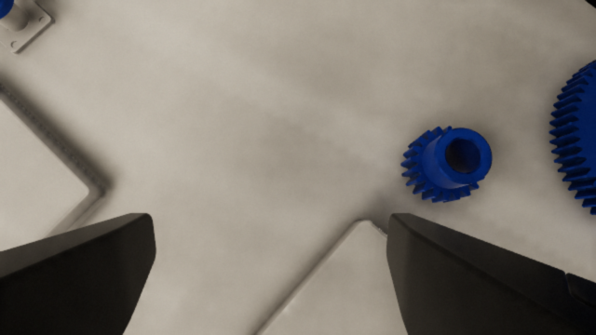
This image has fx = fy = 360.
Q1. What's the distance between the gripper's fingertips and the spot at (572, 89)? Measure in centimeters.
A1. 10.7 cm

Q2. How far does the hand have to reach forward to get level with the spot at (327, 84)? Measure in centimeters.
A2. 5.4 cm

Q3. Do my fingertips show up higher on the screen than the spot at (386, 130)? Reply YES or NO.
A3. NO

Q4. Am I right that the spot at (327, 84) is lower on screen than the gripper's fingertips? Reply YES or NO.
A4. NO

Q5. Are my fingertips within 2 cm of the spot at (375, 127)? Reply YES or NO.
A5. NO

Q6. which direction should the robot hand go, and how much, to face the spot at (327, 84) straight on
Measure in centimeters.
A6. right by 1.6 cm, then up by 2.9 cm

